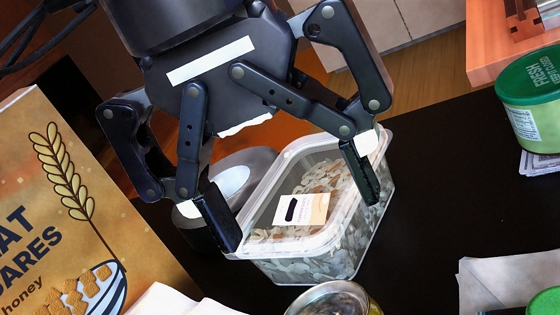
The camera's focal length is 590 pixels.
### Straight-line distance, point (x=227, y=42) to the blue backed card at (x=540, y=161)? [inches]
approx. 14.2in

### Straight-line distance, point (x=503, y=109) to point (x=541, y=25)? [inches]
approx. 8.2in

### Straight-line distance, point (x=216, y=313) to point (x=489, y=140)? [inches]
approx. 13.3in

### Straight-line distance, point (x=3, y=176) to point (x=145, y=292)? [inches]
approx. 6.2in

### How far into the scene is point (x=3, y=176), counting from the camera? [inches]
approx. 19.2in

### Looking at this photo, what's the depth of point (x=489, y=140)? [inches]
approx. 24.2in

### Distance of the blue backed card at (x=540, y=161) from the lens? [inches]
approx. 20.7in

